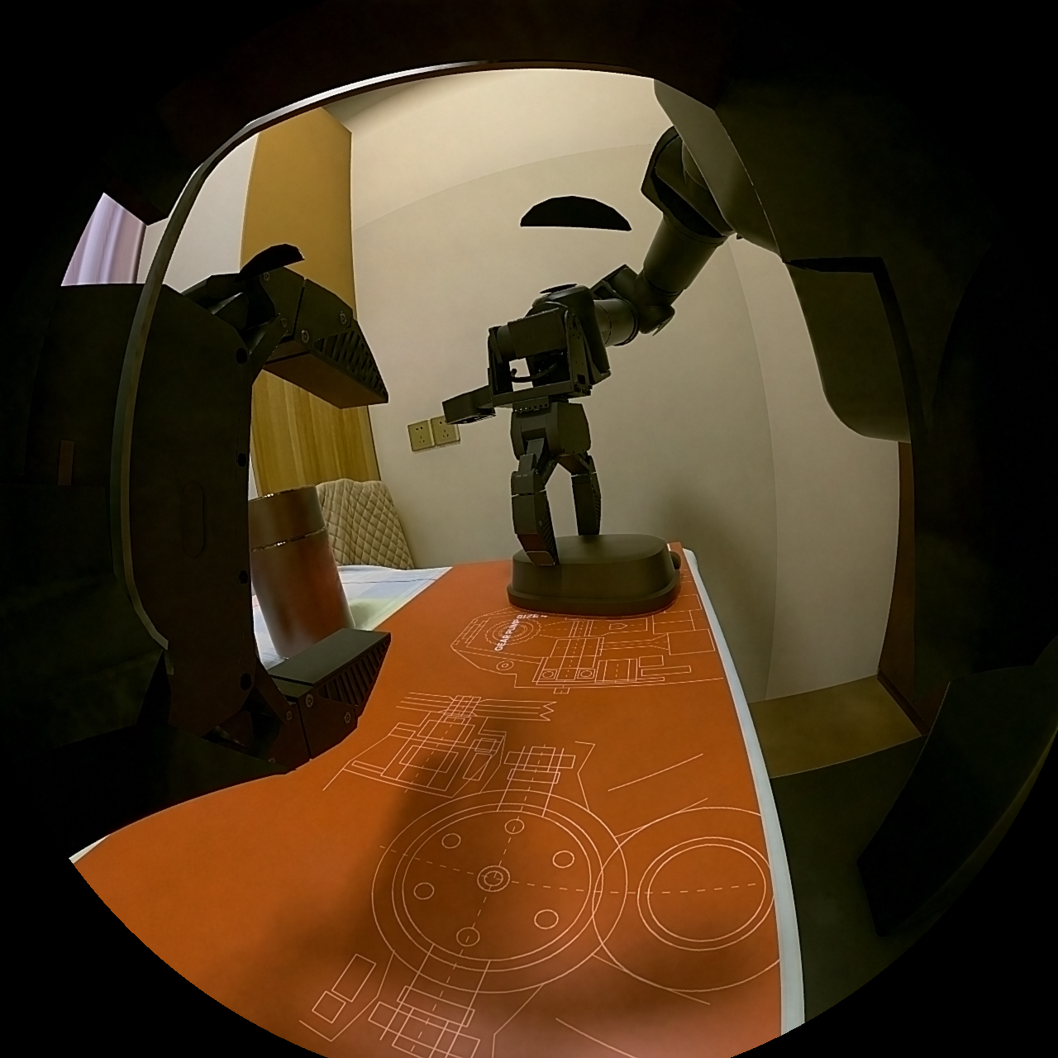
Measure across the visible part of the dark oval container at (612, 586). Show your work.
True size ≈ 18.1 cm
Edges: (511, 576), (680, 576)
Size in pixels = 680 − 511 = 169 px
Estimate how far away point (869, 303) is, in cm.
11.1
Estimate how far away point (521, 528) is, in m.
0.358
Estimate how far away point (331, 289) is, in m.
0.940
